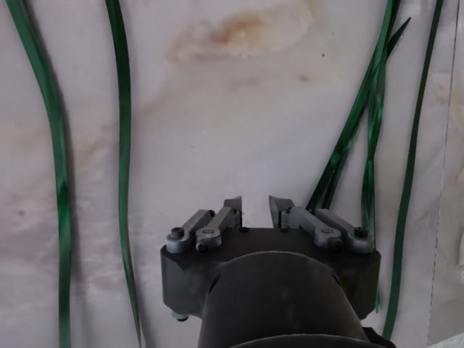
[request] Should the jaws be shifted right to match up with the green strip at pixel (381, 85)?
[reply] yep
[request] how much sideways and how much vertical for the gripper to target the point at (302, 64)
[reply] About 4.5 centimetres right and 11.4 centimetres up.
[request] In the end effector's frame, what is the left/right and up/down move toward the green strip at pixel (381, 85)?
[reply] You'd move 13.3 centimetres right and 9.8 centimetres up.
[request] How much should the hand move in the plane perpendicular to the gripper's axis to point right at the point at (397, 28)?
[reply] Adjust 14.9 centimetres right and 15.5 centimetres up.
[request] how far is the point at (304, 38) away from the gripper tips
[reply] Distance is 15.6 centimetres.
